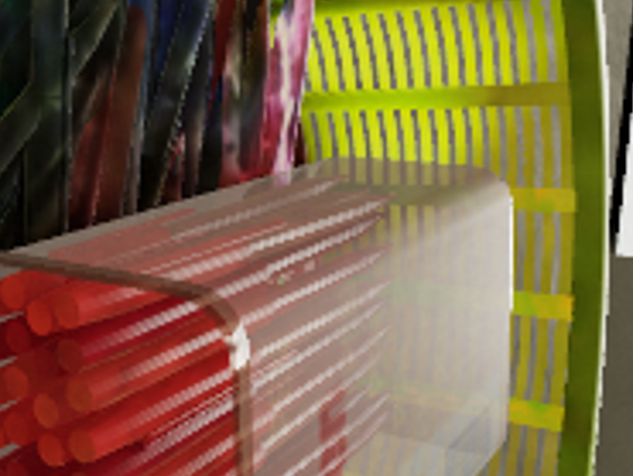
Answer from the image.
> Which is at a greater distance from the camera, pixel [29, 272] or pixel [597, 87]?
pixel [597, 87]
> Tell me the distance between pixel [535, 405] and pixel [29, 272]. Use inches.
8
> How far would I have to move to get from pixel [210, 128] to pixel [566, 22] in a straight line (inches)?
5
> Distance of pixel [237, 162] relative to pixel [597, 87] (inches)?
5
